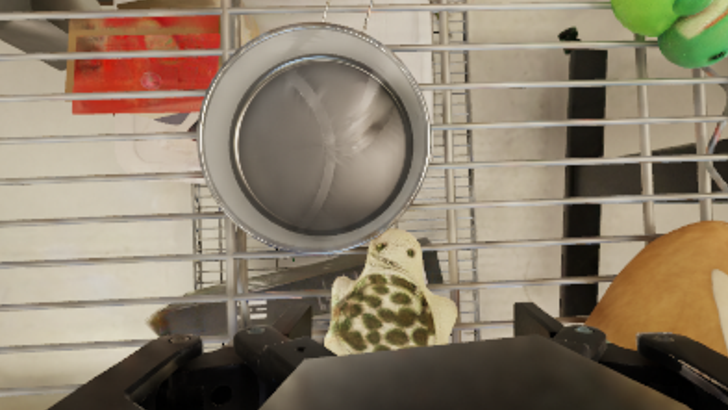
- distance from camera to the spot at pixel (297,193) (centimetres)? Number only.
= 20.6
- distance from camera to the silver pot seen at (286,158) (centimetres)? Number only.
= 20.6
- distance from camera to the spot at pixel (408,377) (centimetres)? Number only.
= 3.6
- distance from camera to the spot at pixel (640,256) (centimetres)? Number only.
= 18.6
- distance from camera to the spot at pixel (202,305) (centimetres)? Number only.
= 68.4
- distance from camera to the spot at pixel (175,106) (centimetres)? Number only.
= 43.5
